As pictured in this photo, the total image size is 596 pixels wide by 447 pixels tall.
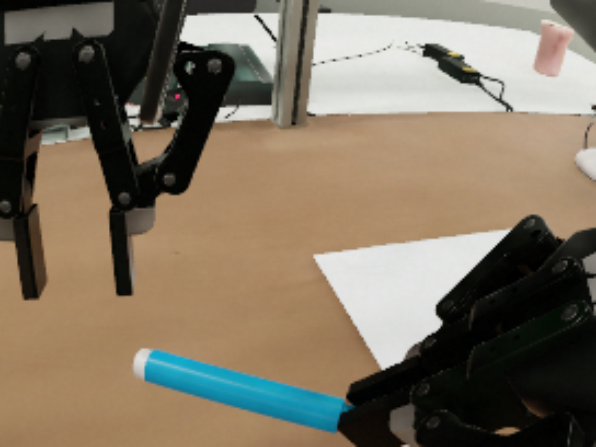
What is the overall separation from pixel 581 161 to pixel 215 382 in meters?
0.795

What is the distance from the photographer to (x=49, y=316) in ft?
1.455

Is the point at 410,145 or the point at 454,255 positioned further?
the point at 410,145

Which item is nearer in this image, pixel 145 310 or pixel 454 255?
pixel 145 310

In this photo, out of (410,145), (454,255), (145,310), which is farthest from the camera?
(410,145)

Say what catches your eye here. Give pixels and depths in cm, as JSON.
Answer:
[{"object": "blue felt pen", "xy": [248, 386], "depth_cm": 21.7}]

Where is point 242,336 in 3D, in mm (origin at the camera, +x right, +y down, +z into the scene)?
(-46, 92, 447)

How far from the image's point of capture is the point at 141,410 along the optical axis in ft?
1.225

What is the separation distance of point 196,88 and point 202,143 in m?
0.021

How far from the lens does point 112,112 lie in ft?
0.646

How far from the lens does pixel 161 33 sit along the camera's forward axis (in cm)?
12.5

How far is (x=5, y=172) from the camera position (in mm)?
197

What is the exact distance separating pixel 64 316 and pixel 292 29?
1.552 feet

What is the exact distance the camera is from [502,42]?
1574 mm

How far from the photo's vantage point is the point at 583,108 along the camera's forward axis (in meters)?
1.135

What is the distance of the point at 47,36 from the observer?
0.189m

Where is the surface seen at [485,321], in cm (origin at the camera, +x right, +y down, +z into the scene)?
(6.4, 3.2, 17.9)

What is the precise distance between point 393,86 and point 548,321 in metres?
0.939
